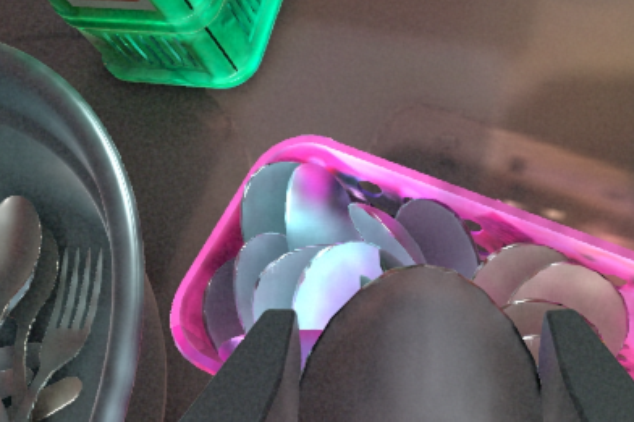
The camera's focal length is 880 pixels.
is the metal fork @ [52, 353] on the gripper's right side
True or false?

false

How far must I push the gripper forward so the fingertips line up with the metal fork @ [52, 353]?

approx. 20.7 cm

